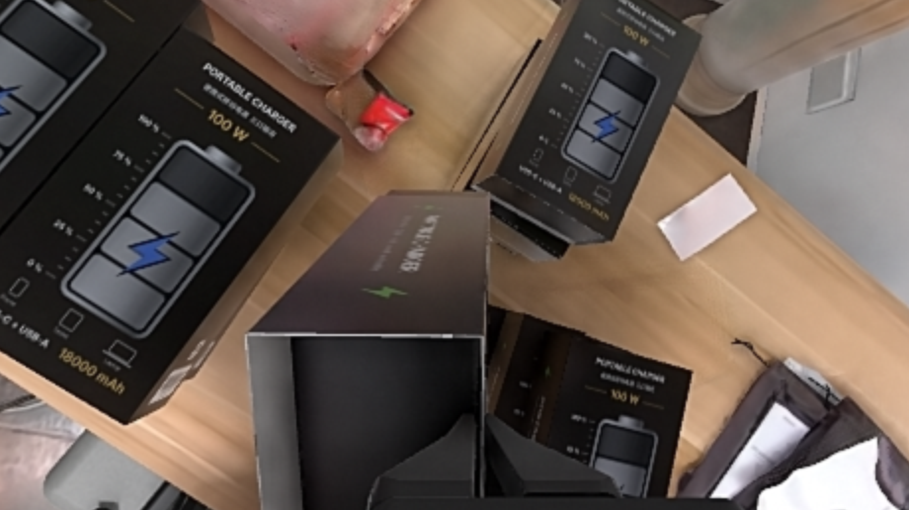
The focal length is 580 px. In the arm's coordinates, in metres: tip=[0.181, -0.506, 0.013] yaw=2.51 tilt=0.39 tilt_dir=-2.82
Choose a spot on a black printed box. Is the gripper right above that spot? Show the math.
Black printed box: pixel (423, 269)
Where the gripper would land: (466, 421)
Error right in the image ≈ -0.016 m
Error up in the image ≈ 0.051 m
Image right, in the arm's axes = (cos(yaw), sin(yaw)) = (cos(2.51), sin(2.51)) = (-0.807, 0.590)
Image up, in the arm's axes = (-sin(yaw), cos(yaw)) = (-0.590, -0.807)
Move = error right × image right + error up × image up = -0.016 × (-0.807, 0.590) + 0.051 × (-0.590, -0.807) = (-0.017, -0.051) m
New position = tip + move = (0.181, -0.506) + (-0.017, -0.051) = (0.164, -0.557) m
Length of the move = √((-0.017)² + (-0.051)²) = 0.054 m
Lined up (within 0.02 m)? 0.054 ≥ 0.02, so no
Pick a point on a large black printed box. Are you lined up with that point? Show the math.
Large black printed box: pixel (82, 311)
Where the gripper would land: (466, 421)
Error right in the image ≈ -0.161 m
Error up in the image ≈ 0.034 m
Image right, in the arm's axes = (cos(yaw), sin(yaw)) = (cos(2.51), sin(2.51)) = (-0.807, 0.590)
Image up, in the arm's axes = (-sin(yaw), cos(yaw)) = (-0.590, -0.807)
Move = error right × image right + error up × image up = -0.161 × (-0.807, 0.590) + 0.034 × (-0.590, -0.807) = (0.110, -0.122) m
New position = tip + move = (0.181, -0.506) + (0.110, -0.122) = (0.291, -0.628) m
Length of the move = √(0.110² + (-0.122)²) = 0.164 m
Lined up (within 0.02 m)? 0.164 ≥ 0.02, so no
